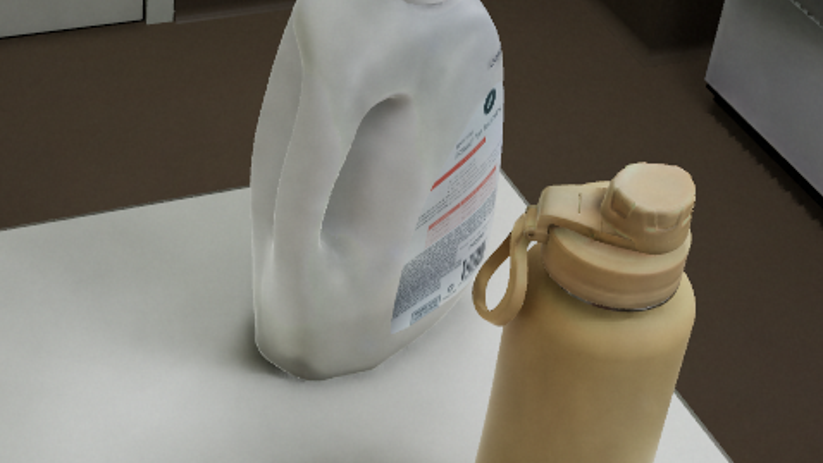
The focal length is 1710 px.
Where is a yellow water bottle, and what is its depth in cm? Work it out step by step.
Location: (600, 314)
Opposite edges: (492, 378), (664, 424)
Span in the image = √((664 - 492)² + (424 - 378)²) = 178 px
Actual span ≈ 8.8 cm
Depth = focal length · actual span / span in the image = 1710 · 8.8 / 178 = 84.5 cm
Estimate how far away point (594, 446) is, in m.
0.83
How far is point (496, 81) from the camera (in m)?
1.02
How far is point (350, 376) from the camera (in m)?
1.04
